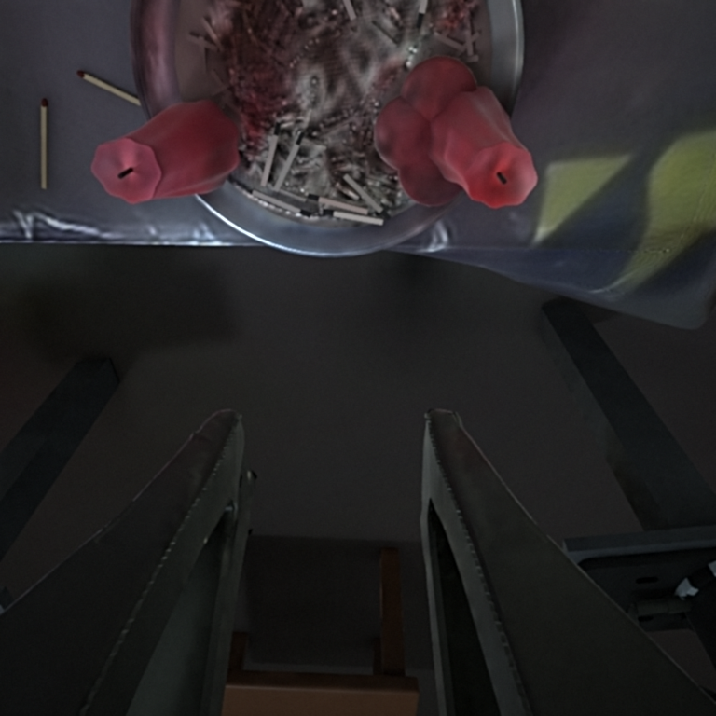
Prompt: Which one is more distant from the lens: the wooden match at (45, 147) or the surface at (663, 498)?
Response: The surface at (663, 498)

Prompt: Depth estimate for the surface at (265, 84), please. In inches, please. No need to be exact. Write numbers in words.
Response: Nine inches

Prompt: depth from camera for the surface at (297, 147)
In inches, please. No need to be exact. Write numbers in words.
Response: Ten inches

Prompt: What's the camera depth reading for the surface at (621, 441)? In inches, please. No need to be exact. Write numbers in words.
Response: Twenty-one inches

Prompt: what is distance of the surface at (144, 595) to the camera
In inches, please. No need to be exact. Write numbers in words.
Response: Two inches

